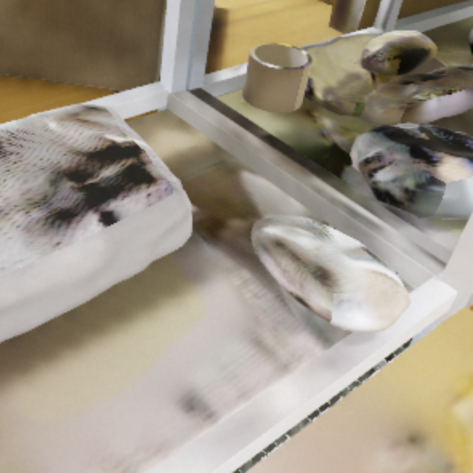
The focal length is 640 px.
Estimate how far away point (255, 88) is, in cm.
85.6
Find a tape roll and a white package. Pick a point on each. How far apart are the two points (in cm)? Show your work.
Tape roll: pixel (274, 71), depth ~ 82.8 cm
White package: pixel (106, 199), depth ~ 55.5 cm
Offset across the image ~ 25.5 cm
Depth offset = 82.8 - 55.5 = 27.3 cm
Total distance = sqrt(offset across the image**2 + depth offset**2) = sqrt(25.5**2 + 27.3**2) = 37.4 cm
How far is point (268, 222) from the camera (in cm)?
62.9
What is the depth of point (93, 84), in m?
0.868
